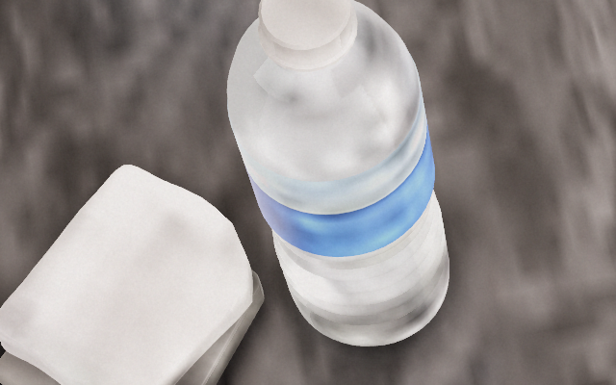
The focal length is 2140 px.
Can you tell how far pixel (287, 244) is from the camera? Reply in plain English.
Pixel (287, 244) is at a depth of 75.6 centimetres.
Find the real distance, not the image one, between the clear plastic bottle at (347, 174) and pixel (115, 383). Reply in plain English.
Going straight from the clear plastic bottle at (347, 174) to pixel (115, 383) covers 15.7 centimetres.
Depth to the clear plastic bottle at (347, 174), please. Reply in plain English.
The depth at the clear plastic bottle at (347, 174) is 68.3 centimetres.
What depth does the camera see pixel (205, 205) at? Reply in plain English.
The distance from the camera to pixel (205, 205) is 82.4 centimetres.
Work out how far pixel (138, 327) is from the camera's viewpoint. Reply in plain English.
The distance between the lens and pixel (138, 327) is 80.2 centimetres.
